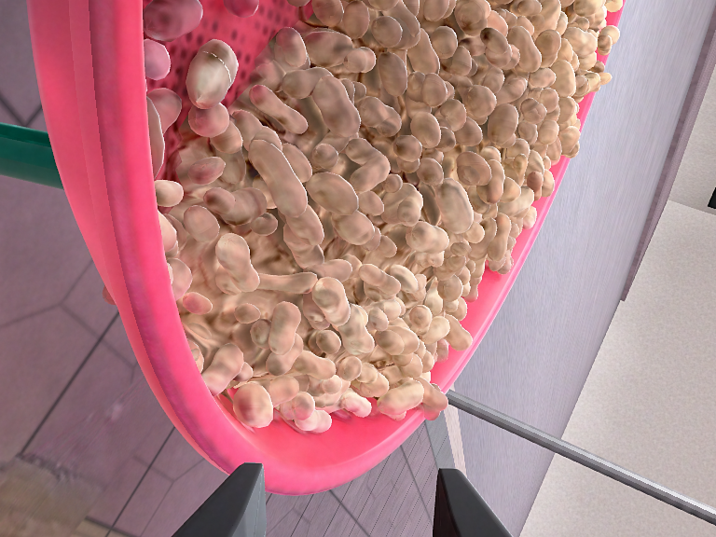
Please report the distance between the lens and point (x=221, y=19).

It's about 0.273 m away.

Give me the range from the camera to point (x=459, y=188).

Somewhere near 0.354 m.

How far away does point (x=377, y=461) sit from the point where this was shot?

Maybe 0.403 m.

Estimate the true distance between point (x=199, y=206) and point (x=221, y=19).

About 0.064 m, straight-line.

Along the viewing direction, how far away is point (x=428, y=136)?

The depth is 0.340 m.

